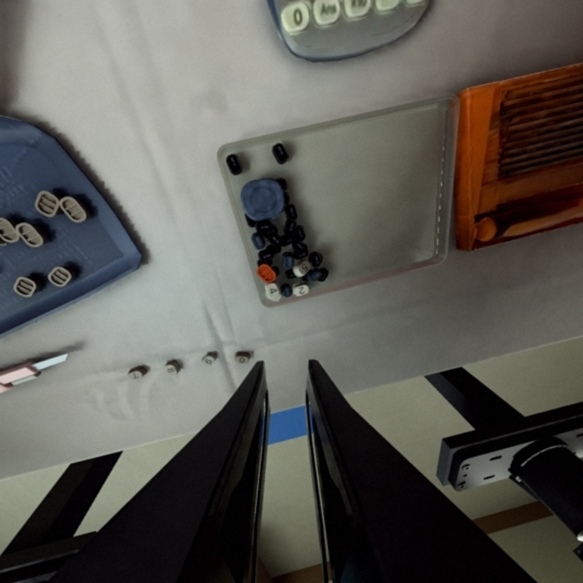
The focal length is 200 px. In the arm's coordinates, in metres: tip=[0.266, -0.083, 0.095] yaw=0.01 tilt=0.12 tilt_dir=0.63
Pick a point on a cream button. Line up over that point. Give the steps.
Cream button: at (8, 235)
Spot straight below the gripper: (277, 315)
Error right in the picture ≈ -0.132 m
Error up in the picture ≈ 0.060 m
Picture right, in the arm's axes = (cos(yaw), sin(yaw)) = (cos(0.01), sin(0.01)) = (1.000, 0.010)
Picture up, in the arm's axes = (-sin(yaw), cos(yaw)) = (-0.010, 1.000)
Move = error right × picture right + error up × picture up = -0.132 × (1.000, 0.010) + 0.060 × (-0.010, 1.000) = (-0.133, 0.059) m
New position = tip + move = (0.266, -0.083) + (-0.133, 0.059) = (0.133, -0.024) m
Distance to move = √((-0.133)² + 0.059²) = 0.145 m
Lined up to begin with (within 0.02 m)? 0.145 ≥ 0.02, so no
